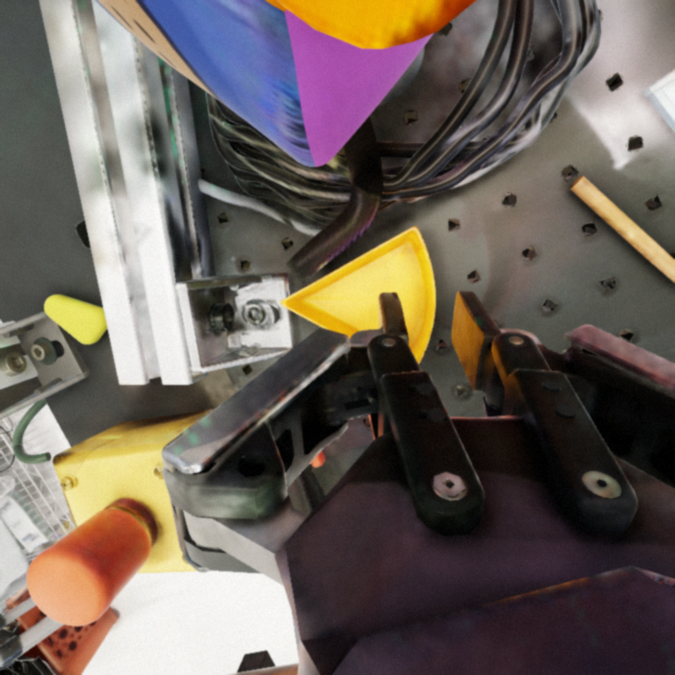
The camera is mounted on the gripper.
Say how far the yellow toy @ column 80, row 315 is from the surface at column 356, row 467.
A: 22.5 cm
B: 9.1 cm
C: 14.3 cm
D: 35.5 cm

A

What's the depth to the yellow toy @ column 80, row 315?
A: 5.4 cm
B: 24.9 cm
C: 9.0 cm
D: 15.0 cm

B

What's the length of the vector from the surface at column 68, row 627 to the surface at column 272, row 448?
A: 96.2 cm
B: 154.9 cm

B

